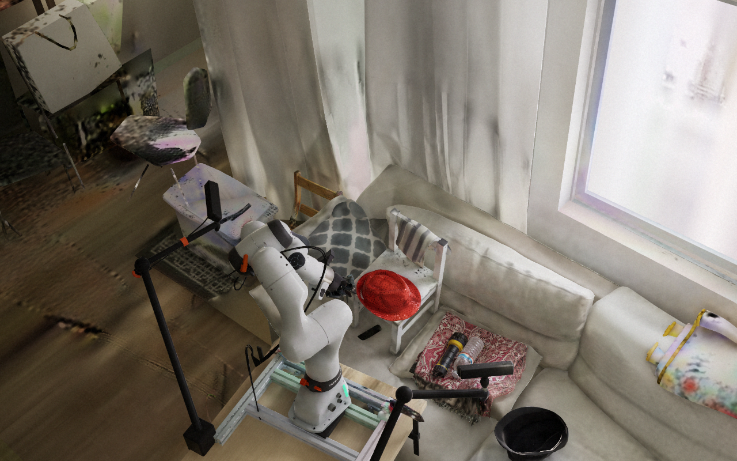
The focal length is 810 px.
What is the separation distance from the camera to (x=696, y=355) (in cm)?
277.7

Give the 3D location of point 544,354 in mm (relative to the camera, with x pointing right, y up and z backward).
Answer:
(698, -489, -3192)

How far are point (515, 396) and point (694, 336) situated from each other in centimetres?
67.4

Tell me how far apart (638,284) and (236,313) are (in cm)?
200.0

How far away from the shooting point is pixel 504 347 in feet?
10.251

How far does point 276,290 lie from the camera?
243.7cm

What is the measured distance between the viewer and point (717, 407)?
2682 mm

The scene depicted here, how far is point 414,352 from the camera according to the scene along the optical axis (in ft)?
10.520

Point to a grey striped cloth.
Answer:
(417, 247)

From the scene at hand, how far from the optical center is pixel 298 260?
2.838 m

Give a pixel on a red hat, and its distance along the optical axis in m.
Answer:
(386, 288), 3.098 m

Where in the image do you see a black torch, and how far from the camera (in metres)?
(454, 342), 3.163 metres

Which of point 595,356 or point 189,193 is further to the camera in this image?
point 189,193

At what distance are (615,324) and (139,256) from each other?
263.8cm

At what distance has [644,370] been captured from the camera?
2.878 meters

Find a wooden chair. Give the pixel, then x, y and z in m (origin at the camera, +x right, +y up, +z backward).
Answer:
(322, 191), at (-0.210, 0.181, -3.704)

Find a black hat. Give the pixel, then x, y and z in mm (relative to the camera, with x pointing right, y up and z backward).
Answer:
[523, 439], at (563, -758, -2929)

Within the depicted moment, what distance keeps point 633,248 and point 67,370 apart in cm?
268.8

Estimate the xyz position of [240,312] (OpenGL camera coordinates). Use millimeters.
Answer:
(-650, -418, -4114)

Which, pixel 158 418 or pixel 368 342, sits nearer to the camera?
pixel 368 342

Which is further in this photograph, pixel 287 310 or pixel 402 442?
pixel 402 442

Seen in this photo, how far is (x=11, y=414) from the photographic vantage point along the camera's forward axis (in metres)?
3.761
